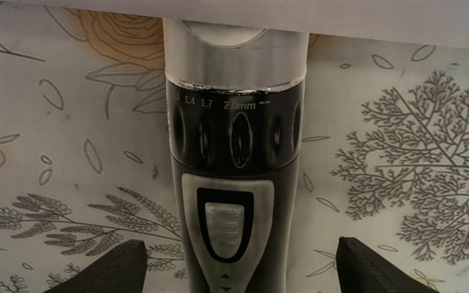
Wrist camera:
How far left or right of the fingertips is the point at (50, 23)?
57 mm left
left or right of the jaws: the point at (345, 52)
right
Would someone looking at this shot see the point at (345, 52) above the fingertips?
yes
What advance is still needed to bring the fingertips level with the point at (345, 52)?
42 mm
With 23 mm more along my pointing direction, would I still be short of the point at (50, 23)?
yes
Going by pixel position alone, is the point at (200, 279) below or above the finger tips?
below
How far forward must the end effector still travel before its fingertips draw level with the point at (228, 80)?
6 mm
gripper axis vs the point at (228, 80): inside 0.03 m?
no
